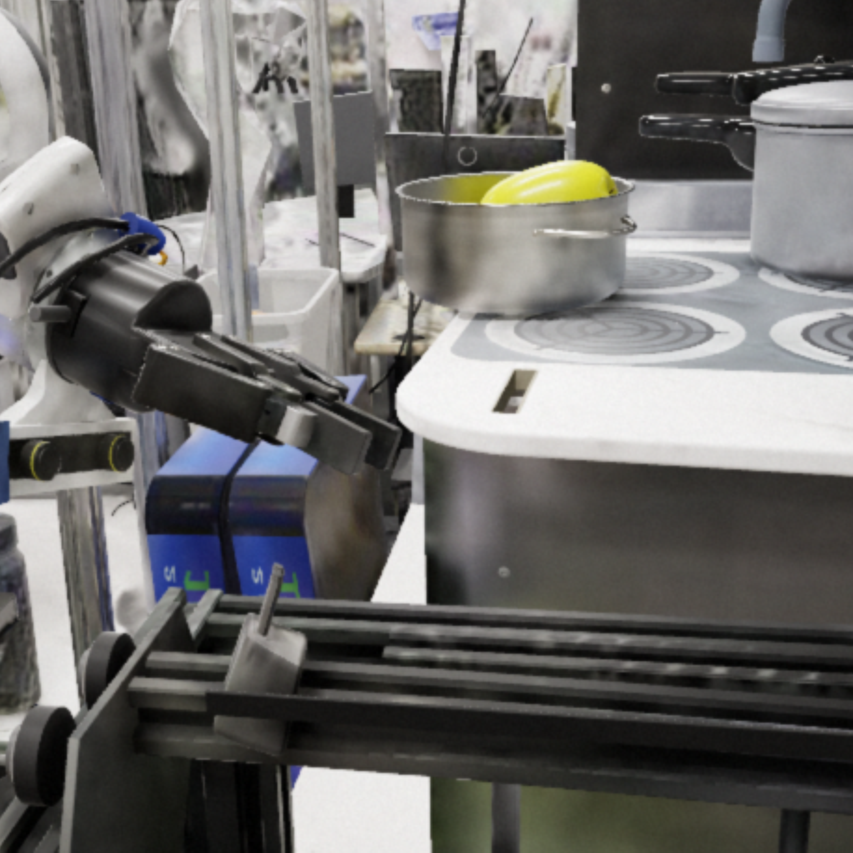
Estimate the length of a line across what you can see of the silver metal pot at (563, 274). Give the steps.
Actual size: about 11.1 cm
Edges: (402, 247), (627, 237)
Size in pixels = sqrt((627 - 402)^2 + (247 - 237)^2) = 225 px
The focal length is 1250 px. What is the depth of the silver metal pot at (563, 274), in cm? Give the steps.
Distance = focal length * actual size / size in pixels = 1250 * 11.1 / 225 = 61.7 cm
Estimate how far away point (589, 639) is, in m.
0.379
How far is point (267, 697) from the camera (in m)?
0.291
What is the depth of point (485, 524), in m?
0.525
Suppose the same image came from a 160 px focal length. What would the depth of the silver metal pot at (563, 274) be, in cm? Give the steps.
Distance = focal length * actual size / size in pixels = 160 * 11.1 / 225 = 7.9 cm
